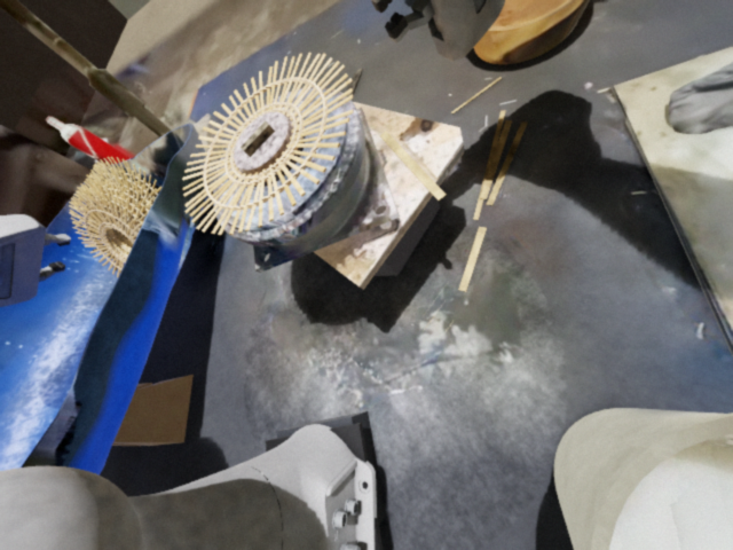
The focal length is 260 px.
Prompt: Find the real distance, not the image one, between the spot at column 381, row 111 and the spot at column 71, row 489. A rough figure will do. Reply in plain English.
Response: Somewhere around 50 cm.

Prompt: Of the spot at column 21, row 548 and the spot at column 71, row 489, which lies nearer to the camera? Reply in plain English.
Response: The nearer one is the spot at column 21, row 548.

Prompt: At what distance from the camera does the spot at column 441, row 39 appear? A rough figure will do. Reply in plain English.
Response: I'd say 31 cm.

Prompt: If you measured from the camera, how much farther would the spot at column 470, row 99 be than the spot at column 263, row 237? A rough figure will do. Reply in plain English.
Response: About 26 cm further away.

Prompt: distance camera the spot at column 144, row 324
A rough figure will do. Reply in plain English.
Response: Maybe 49 cm.

Prompt: Please determine how far apart the spot at column 470, row 99 and the spot at column 263, row 237 are. A rough figure will do. Reply in plain English.
Response: approx 54 cm

